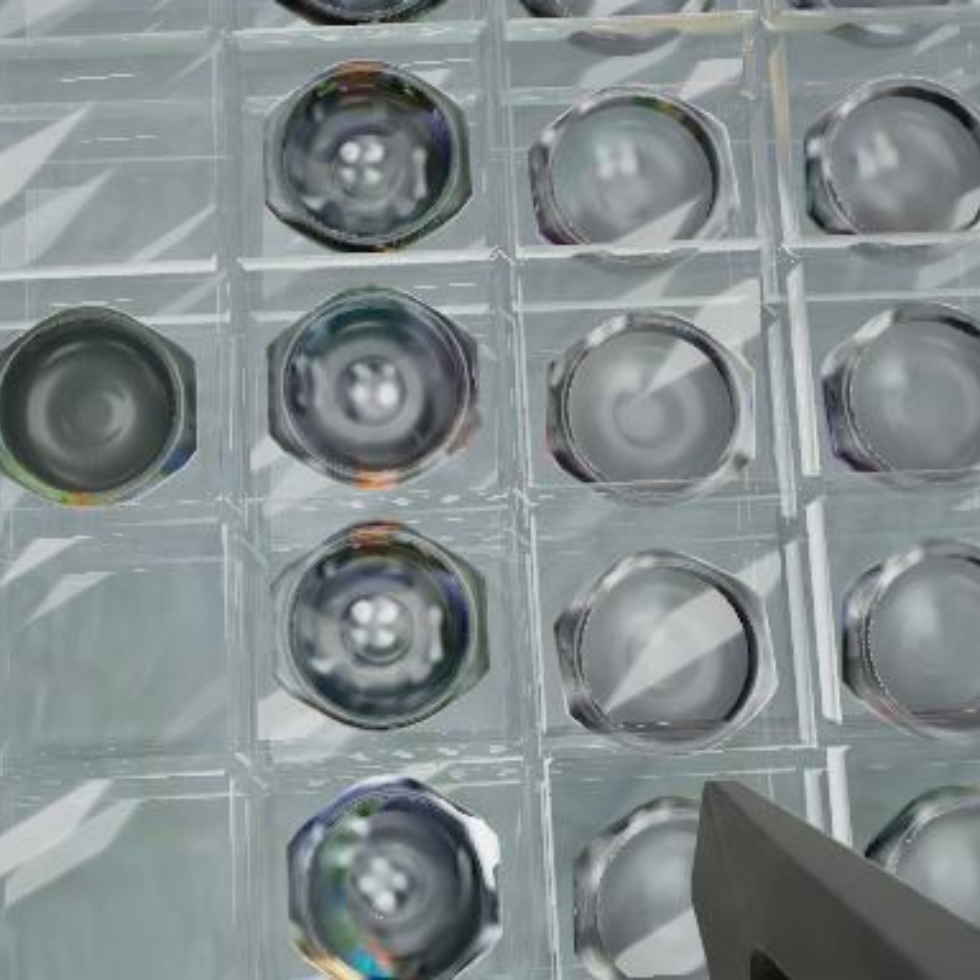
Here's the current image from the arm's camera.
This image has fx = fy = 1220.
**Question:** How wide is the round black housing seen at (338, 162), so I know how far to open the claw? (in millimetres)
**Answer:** roughly 52 mm

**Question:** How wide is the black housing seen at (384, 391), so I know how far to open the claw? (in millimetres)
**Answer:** roughly 52 mm

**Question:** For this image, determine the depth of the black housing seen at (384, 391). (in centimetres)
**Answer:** roughly 30.6 cm

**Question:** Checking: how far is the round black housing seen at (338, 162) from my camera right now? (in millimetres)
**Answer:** roughly 314 mm

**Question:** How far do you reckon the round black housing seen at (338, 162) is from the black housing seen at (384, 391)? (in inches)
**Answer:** roughly 2.4 in

